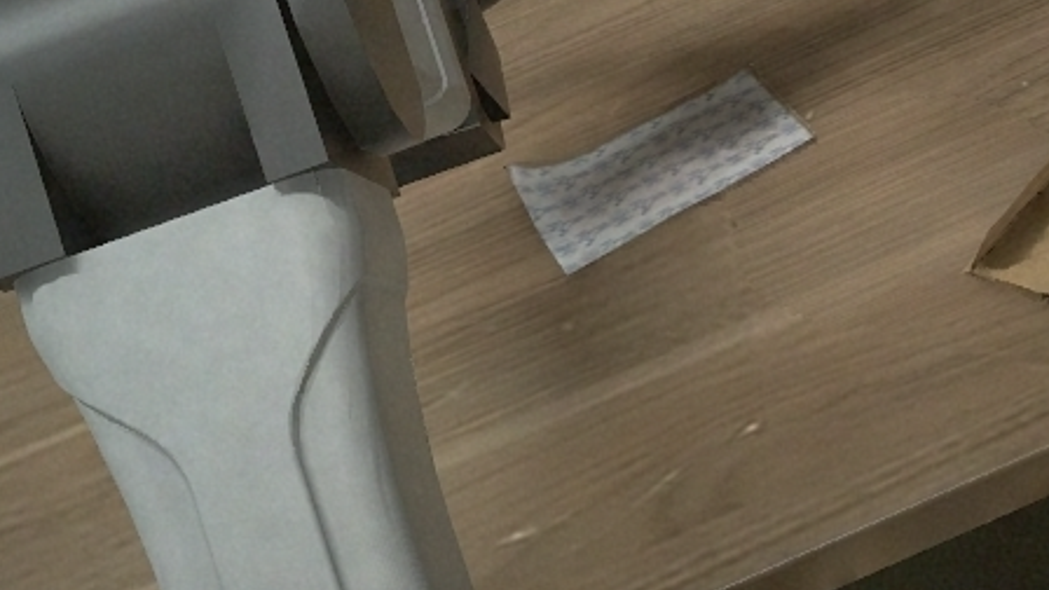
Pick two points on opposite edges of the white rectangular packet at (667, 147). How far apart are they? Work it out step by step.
True size ~ 12.3 cm
Edge pixels: (533, 222), (773, 89)
Apparent size = sqrt((773 - 533)**2 + (222 - 89)**2) = 274 px
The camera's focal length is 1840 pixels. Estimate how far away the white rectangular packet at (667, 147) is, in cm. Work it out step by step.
Depth = focal length * true size / apparent size = 1840 * 12.3 / 274 = 82.6 cm
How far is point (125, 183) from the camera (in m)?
0.35
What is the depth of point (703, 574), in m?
0.63
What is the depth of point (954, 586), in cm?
162.2
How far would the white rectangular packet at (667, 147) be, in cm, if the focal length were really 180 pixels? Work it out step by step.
Depth = focal length * true size / apparent size = 180 * 12.3 / 274 = 8.1 cm
